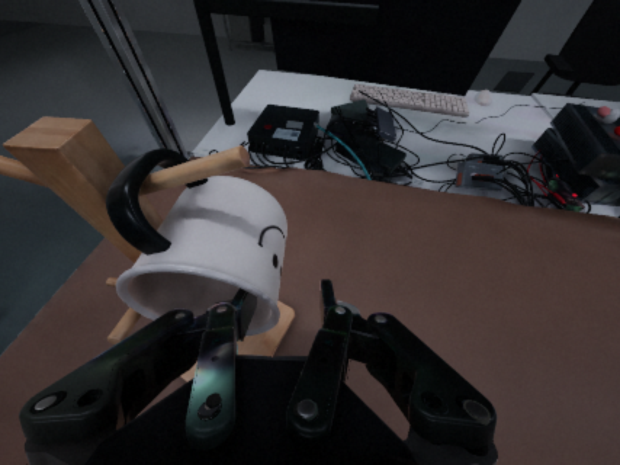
Order the keyboard at (427, 100) and the spot at pixel (12, 311) by distance to the camera: which is closest? Tell me briefly.
The keyboard at (427, 100) is nearer.
Taking the spot at pixel (163, 151) as the closer one, how much farther is the spot at pixel (347, 2) in cm? Tell me briefly.
40.7 centimetres behind.
Depth check: which is nearer the camera, the spot at pixel (555, 410) or the wooden cup rack at (44, 157)? Tell me briefly.
I'd say the wooden cup rack at (44, 157).
Distance from the keyboard at (427, 100) to the wooden cup rack at (44, 157) in cm? Tell me briefly.
Estimated: 107.5 centimetres.
What's the camera depth reading for the spot at pixel (103, 318) in cm? Tell me briefly.
Estimated at 38.0 centimetres.
depth of the spot at pixel (596, 141)
[cm] Tell me briefly.
About 56.1 centimetres.
